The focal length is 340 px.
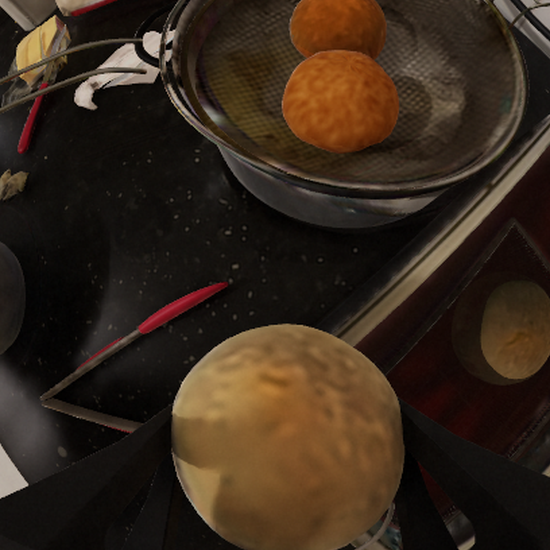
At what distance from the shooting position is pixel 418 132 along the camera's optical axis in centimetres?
22.7

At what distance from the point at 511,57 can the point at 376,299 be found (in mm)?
215

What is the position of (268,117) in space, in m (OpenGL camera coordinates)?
(-0.005, 0.123, -0.244)

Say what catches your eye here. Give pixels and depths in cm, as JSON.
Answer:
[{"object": "wire frying basket", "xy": [433, 321], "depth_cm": 16.7}, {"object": "golden fried ball", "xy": [337, 103], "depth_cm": 18.2}]

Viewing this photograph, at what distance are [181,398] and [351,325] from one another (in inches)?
3.84

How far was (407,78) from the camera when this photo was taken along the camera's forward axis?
238 millimetres

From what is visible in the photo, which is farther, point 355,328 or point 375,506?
point 355,328

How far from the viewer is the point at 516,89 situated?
0.169 metres

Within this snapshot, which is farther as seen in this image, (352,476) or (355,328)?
(355,328)

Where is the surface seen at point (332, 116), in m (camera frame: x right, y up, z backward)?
(0.035, 0.097, -0.188)

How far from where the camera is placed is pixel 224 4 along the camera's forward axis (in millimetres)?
215

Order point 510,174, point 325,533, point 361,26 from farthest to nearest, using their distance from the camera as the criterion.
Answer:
point 361,26, point 510,174, point 325,533

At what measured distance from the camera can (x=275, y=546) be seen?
0.063 metres

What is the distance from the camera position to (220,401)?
7.7 cm

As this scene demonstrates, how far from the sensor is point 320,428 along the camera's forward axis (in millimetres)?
69

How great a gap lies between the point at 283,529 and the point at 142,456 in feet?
0.121

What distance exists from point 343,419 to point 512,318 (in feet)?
0.507

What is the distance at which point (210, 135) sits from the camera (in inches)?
7.01
